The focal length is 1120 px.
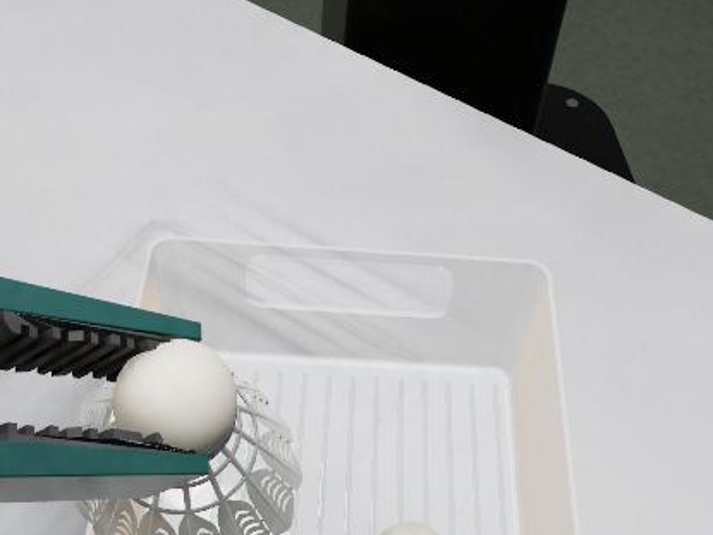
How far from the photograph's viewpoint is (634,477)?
1.540ft

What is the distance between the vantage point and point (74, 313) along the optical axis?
8.95 inches

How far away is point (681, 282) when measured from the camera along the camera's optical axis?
1.778 ft

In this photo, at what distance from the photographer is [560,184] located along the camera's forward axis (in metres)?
0.581

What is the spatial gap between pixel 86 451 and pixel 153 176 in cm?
35.9

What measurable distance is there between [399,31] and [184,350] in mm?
480

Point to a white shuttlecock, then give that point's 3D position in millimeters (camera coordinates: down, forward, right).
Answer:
(188, 412), at (29, 231, -34)

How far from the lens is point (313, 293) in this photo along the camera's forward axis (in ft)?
1.716

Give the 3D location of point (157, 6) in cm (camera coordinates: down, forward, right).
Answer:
(-15.2, 65.6, -11.6)

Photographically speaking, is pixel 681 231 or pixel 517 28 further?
pixel 517 28

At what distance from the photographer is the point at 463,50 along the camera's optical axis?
0.702 metres

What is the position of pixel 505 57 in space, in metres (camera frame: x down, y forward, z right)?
(-0.134, 0.710, 0.096)

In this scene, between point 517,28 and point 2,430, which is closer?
point 2,430

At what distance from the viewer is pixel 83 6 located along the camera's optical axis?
0.651m

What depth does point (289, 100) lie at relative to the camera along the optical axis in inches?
24.00

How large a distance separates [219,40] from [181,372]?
0.435 meters

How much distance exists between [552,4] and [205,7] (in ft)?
0.691

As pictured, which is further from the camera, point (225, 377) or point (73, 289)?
point (73, 289)
